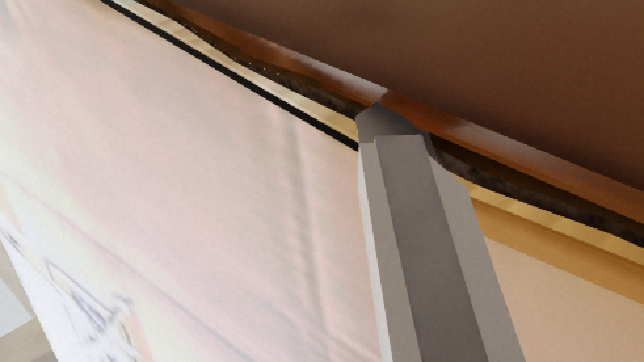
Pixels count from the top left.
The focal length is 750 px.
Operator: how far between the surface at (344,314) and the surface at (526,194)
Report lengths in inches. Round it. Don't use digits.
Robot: three inches
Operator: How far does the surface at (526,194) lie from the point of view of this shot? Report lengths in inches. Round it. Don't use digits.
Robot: five inches
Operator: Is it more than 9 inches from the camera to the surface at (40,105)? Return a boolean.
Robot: true
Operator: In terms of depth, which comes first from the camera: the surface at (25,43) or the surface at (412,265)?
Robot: the surface at (412,265)
